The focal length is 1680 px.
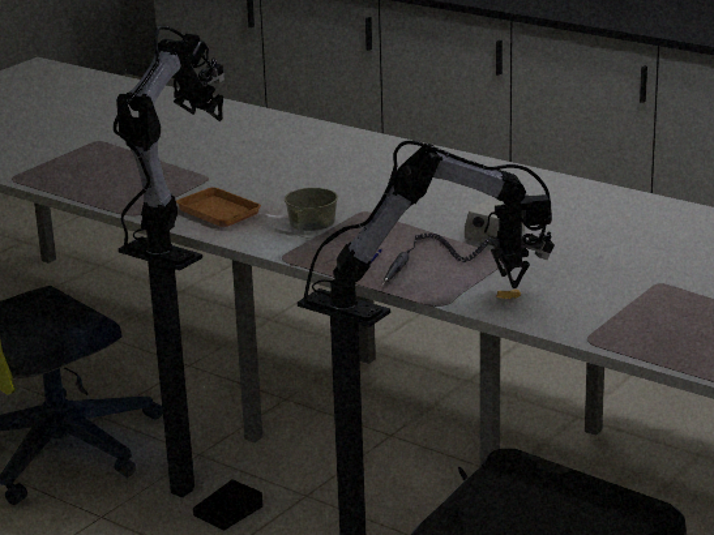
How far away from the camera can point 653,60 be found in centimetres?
591.5

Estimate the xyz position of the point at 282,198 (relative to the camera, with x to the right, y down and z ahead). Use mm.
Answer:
(-217, -200, 4889)

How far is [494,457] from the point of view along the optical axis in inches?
163.25

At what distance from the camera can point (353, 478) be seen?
172.99 inches

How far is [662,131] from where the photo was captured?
5.997 meters

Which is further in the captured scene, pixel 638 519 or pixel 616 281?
pixel 616 281

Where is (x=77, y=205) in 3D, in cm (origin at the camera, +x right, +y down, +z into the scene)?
(-81.5, -18.1, 489.4)

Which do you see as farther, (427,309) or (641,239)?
(641,239)

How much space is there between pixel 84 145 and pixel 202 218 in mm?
763

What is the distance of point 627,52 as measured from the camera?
5966mm

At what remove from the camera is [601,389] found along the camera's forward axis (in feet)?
16.549

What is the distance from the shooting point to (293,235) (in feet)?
15.251

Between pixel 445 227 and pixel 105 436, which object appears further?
pixel 105 436

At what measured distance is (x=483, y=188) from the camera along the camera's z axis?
4.095 m

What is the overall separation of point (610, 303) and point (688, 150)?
1.908 meters

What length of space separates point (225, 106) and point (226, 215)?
3.099ft

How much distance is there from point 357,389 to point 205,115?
1575 millimetres
